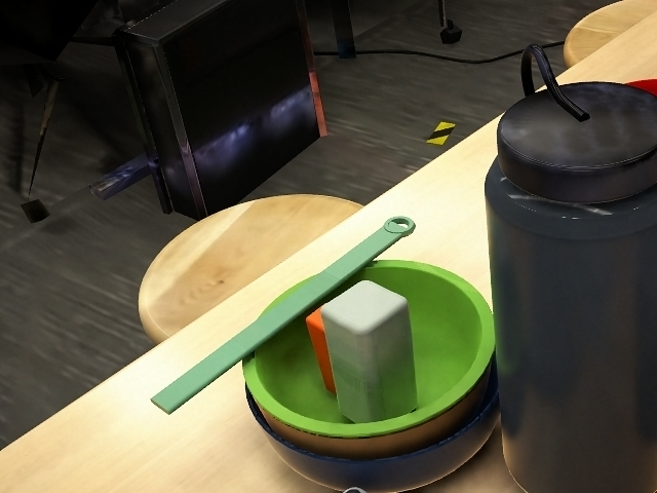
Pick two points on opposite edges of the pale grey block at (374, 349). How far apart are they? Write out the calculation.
Actual size ≈ 4.6 cm
Edge pixels: (329, 359), (412, 342)
Size in pixels = √((412 - 329)² + (359 - 342)²) = 85 px
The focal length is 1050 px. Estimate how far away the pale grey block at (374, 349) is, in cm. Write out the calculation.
Depth = focal length · actual size / size in pixels = 1050 · 4.6 / 85 = 56.8 cm
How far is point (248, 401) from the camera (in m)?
0.589
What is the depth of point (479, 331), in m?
0.582
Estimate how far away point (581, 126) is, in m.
0.448
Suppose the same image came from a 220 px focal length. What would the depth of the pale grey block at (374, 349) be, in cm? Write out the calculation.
Depth = focal length · actual size / size in pixels = 220 · 4.6 / 85 = 11.9 cm
